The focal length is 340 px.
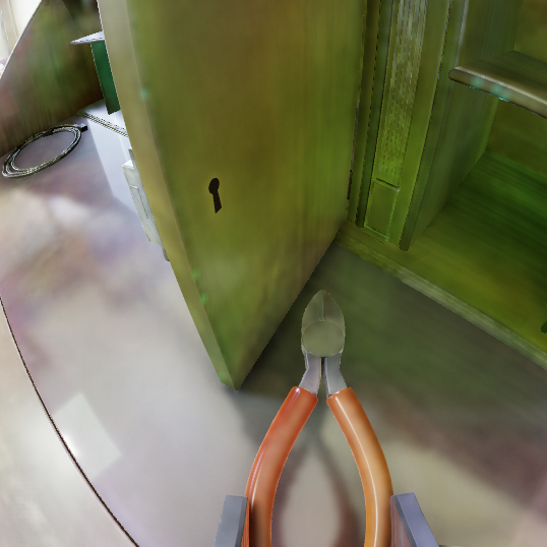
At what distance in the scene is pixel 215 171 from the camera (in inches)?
3.63

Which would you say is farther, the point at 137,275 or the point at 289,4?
the point at 137,275

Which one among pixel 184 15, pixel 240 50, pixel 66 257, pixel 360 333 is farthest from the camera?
pixel 66 257

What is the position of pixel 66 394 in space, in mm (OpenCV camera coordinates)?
(-125, 72, 171)

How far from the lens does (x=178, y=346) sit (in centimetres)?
19.3

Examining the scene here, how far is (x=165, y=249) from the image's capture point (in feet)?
0.33

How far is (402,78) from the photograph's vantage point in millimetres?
152

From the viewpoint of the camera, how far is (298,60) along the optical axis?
107 mm

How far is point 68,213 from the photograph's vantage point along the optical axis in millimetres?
294

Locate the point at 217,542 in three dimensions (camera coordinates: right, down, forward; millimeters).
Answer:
(-16, 70, 69)

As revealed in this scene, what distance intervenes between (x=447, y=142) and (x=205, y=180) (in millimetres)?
165

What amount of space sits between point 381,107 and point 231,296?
13.9cm

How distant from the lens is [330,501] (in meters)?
0.13

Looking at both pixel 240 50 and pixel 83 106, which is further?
pixel 83 106

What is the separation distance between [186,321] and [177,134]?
14.8 centimetres

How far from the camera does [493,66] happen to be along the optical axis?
0.15 metres

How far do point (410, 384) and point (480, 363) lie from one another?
0.05 m
